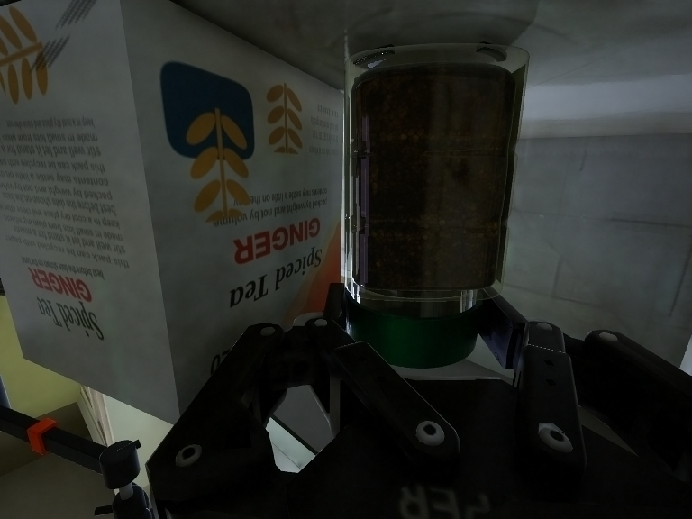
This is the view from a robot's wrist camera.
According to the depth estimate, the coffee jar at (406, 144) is 106 millimeters from the camera.
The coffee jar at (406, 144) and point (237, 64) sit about 63 millimeters from each other.
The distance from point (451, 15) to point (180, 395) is 140 millimeters.
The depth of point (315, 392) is 115 millimeters.
